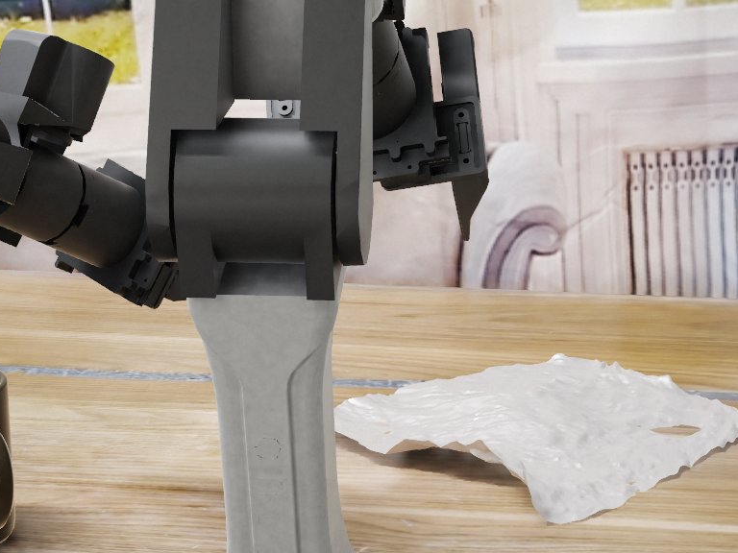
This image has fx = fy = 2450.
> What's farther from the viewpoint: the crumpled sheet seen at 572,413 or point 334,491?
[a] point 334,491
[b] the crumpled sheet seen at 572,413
b
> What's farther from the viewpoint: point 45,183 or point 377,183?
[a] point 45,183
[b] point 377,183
b
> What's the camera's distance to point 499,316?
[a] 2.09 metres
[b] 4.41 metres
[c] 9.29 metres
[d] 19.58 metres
a
